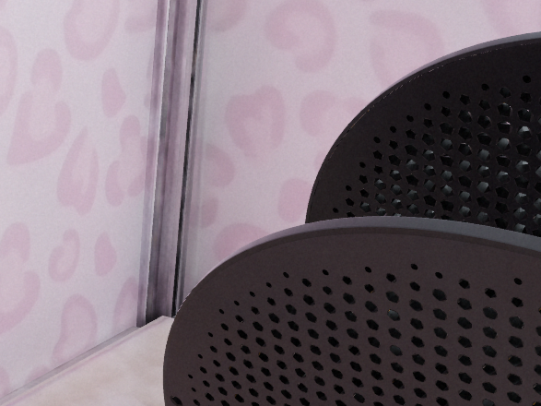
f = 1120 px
Measure the straight-line distance from the point at x=217, y=29 to the point at x=301, y=345. Answer in metres. Round it. Format: JSON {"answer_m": 0.69}
Measure the straight-line distance from the point at x=474, y=389 to the point at x=274, y=227. Answer in metres. Round it. Format: JSON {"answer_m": 0.70}
Measure the straight-line distance from the point at x=58, y=178 to the point at x=499, y=394. Answer in metres. Round it. Format: JSON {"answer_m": 0.61}
Guess how far the point at x=58, y=178 is from the lens. Answer in metres. Round it. Format: JSON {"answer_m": 0.78}
Find the depth of the point at x=217, y=29. Answer in metres. Round it. Format: JSON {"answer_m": 0.89}
